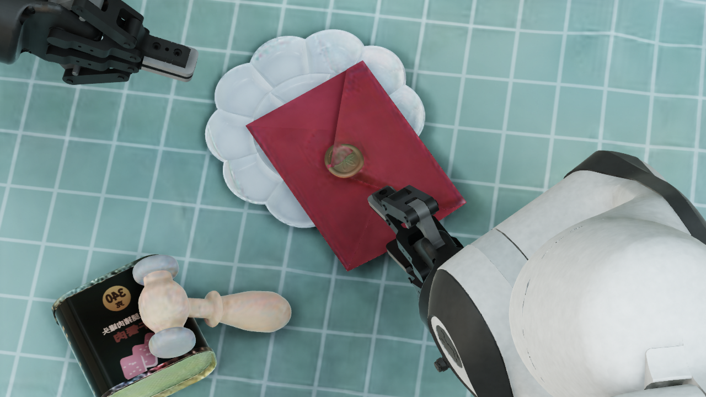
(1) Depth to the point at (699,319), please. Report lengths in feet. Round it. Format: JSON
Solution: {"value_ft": 4}
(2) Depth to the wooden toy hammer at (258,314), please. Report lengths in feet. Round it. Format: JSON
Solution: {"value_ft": 6}
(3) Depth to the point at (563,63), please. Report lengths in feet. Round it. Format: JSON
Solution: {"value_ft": 6}
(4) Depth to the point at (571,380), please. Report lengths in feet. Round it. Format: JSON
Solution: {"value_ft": 4}
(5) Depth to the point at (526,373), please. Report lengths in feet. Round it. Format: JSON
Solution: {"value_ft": 5}
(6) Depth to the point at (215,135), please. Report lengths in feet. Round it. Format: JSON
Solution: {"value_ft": 6}
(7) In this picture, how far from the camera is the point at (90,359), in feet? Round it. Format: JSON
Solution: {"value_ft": 6}
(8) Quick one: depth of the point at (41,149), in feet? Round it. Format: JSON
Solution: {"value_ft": 6}
